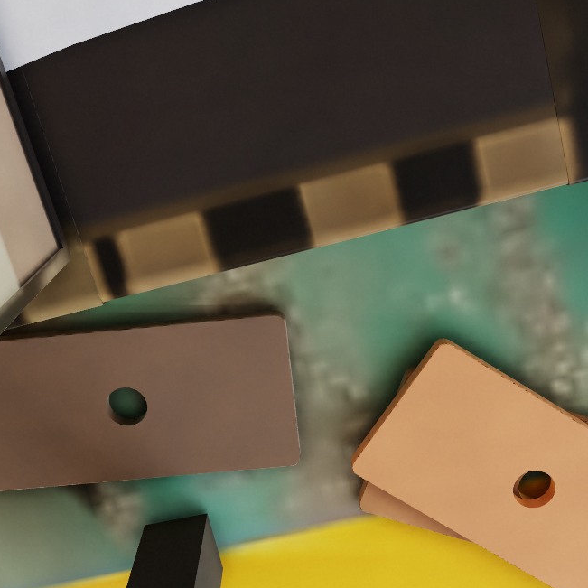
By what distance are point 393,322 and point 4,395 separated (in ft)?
0.791

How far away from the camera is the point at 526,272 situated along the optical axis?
1.613 feet

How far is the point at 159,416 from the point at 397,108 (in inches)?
13.36

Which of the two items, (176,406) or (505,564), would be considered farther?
(505,564)

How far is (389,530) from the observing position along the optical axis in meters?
0.547

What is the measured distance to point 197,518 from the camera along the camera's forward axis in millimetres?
536

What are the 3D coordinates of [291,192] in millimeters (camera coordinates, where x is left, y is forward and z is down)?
(1, 221, -27)

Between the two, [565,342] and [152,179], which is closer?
[152,179]

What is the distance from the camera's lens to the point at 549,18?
0.678ft

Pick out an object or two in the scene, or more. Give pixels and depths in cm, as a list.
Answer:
- panel (472,426): 50.2 cm

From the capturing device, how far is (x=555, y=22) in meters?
0.207

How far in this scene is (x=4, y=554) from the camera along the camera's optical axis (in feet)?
1.812

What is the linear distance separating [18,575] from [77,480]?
0.091 meters

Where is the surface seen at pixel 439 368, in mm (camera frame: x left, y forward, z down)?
(-85, 491, 44)

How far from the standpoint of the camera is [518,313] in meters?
0.500

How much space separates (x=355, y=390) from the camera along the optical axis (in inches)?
20.30

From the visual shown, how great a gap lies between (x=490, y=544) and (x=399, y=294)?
169 mm

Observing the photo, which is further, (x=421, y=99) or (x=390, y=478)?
(x=390, y=478)
